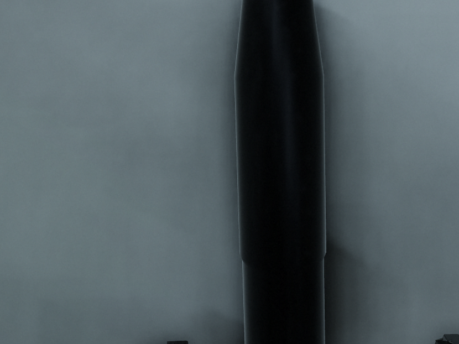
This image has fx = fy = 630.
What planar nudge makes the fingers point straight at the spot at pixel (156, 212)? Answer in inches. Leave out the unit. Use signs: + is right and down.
(-1, -1)
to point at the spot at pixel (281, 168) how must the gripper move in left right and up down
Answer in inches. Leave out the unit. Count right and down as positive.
(0, -1)
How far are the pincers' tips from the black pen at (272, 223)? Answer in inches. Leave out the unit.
1
